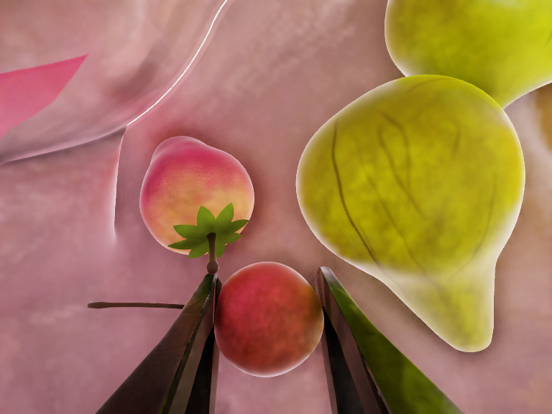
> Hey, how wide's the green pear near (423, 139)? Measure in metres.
0.054 metres
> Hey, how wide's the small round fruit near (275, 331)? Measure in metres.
0.036 metres
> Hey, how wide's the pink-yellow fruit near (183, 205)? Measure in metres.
0.049 metres
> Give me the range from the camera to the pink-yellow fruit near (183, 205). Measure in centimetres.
10.0 centimetres
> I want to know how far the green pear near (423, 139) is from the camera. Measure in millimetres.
54 millimetres
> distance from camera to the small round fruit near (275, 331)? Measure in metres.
0.076 metres
